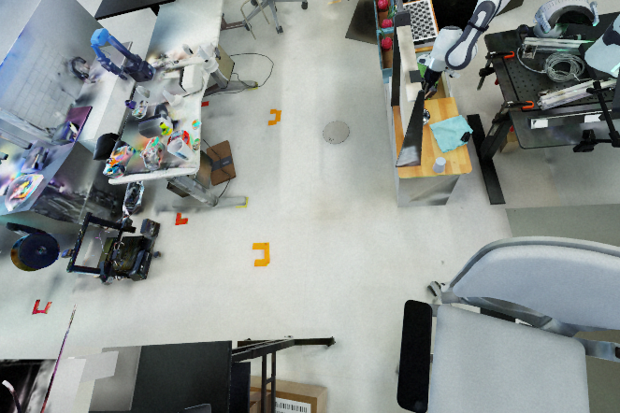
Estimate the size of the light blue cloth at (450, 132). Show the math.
Real size ≈ 16.2 cm
Opposite edges: (435, 139), (468, 125)
Size in pixels = √((468 - 435)² + (139 - 125)²) = 36 px
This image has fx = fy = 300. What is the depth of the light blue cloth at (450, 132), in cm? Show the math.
Distance = focal length · real size / size in pixels = 300 · 16.2 / 36 = 135.0 cm
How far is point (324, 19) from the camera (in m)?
2.731
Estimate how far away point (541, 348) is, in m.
0.999
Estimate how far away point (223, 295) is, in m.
1.845
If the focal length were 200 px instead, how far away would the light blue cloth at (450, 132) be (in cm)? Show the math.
Distance = focal length · real size / size in pixels = 200 · 16.2 / 36 = 90.0 cm
